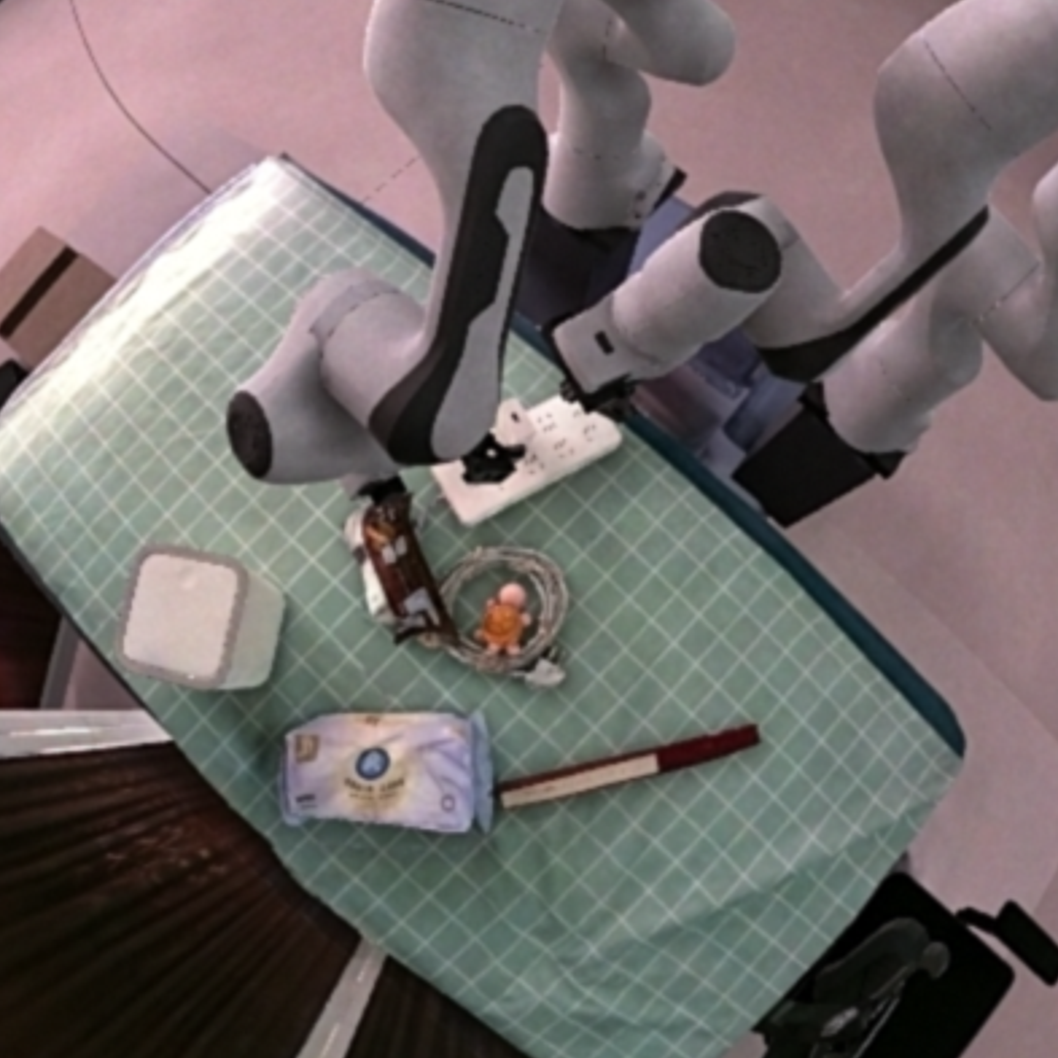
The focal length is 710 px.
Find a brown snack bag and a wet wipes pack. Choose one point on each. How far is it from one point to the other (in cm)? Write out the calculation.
Brown snack bag: at (375, 534), depth ≈ 83.2 cm
Wet wipes pack: at (437, 763), depth ≈ 77.6 cm
Difference across the image ≈ 27.0 cm
Depth difference = 83.2 - 77.6 = 5.6 cm
Total distance = √(difference across the image² + depth difference²) = √(27.0² + 5.6²) = 27.6 cm
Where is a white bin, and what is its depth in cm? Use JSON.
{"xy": [168, 607], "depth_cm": 69.5}
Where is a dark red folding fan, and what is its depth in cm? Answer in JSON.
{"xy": [695, 755], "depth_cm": 81.6}
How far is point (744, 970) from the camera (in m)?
0.790
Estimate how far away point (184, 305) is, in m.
0.910
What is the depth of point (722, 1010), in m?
0.783
